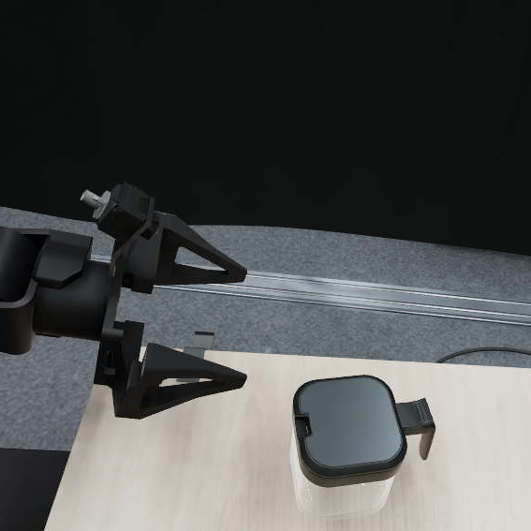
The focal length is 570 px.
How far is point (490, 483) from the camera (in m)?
0.460
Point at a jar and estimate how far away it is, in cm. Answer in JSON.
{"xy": [363, 458], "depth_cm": 37.4}
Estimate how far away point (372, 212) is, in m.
1.549
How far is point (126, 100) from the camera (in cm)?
135.7
